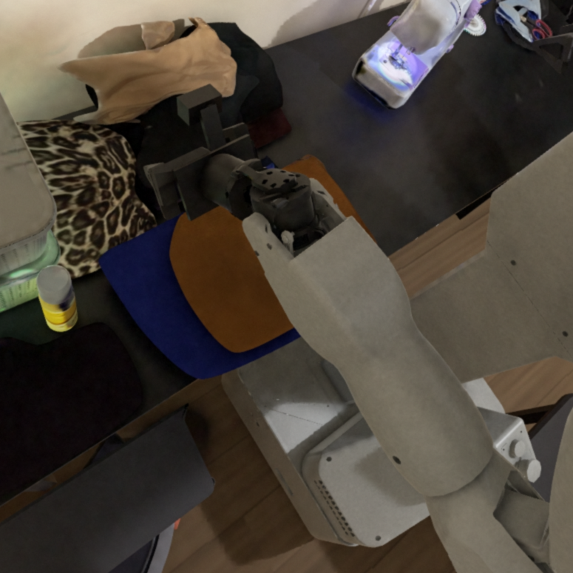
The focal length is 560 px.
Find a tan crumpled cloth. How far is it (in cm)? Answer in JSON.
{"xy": [118, 102], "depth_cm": 80.3}
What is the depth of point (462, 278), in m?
0.79
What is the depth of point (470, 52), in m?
1.29
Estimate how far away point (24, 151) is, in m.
0.57
